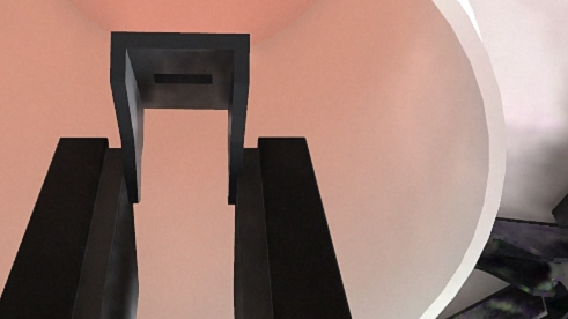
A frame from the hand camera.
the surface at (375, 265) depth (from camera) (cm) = 12.7
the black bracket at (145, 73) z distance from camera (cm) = 9.3
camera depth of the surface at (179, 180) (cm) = 16.7
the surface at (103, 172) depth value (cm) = 10.4
